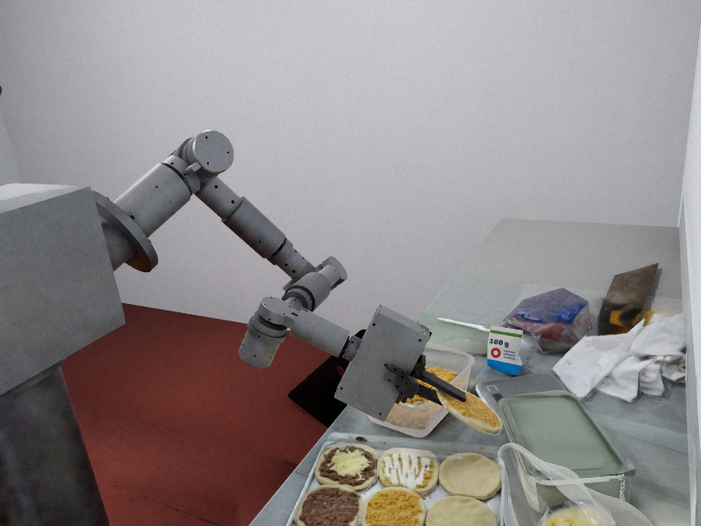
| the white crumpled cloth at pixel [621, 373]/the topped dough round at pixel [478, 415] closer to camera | the topped dough round |
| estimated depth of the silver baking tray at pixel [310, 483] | 95.3cm |
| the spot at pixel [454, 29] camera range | 243.4cm |
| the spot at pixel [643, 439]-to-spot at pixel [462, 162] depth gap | 163.8cm |
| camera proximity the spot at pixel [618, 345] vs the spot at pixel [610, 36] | the spot at pixel [618, 345] |
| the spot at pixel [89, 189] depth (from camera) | 80.2cm |
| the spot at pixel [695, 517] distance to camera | 76.8cm |
